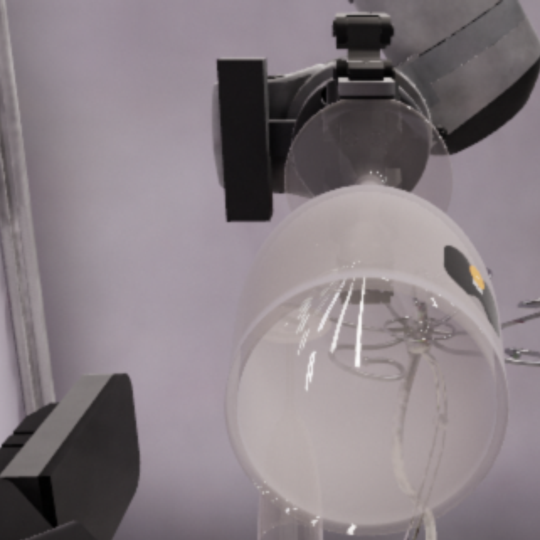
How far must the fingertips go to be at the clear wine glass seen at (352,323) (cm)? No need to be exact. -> 9 centimeters
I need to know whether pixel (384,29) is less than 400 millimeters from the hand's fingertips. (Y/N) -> Y
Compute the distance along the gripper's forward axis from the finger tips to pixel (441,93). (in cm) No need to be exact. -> 43 centimeters
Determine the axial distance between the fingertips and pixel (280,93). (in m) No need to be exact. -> 0.37 meters
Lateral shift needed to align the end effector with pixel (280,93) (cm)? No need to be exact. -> left 5 centimeters
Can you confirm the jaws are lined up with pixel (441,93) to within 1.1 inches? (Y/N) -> N
